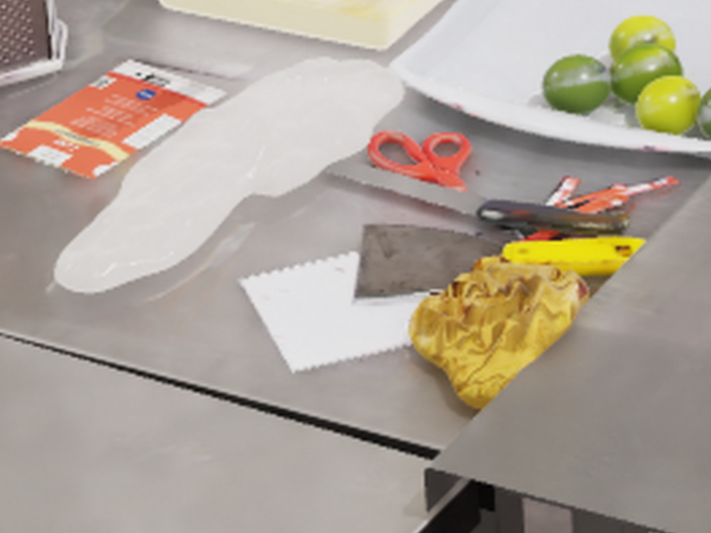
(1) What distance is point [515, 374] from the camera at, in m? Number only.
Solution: 2.99
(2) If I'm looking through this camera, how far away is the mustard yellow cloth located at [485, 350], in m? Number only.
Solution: 3.03
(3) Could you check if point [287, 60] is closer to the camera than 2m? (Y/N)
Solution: N
